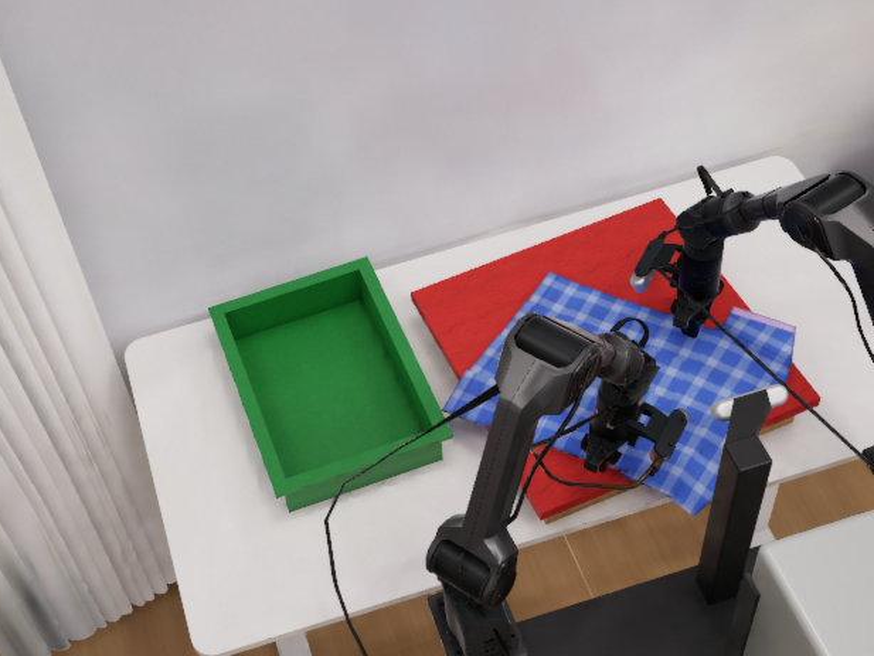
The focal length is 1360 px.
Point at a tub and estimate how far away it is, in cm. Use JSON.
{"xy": [308, 403], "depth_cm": 216.0}
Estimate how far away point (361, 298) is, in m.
2.281
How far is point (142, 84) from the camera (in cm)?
191.8
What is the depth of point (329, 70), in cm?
199.3
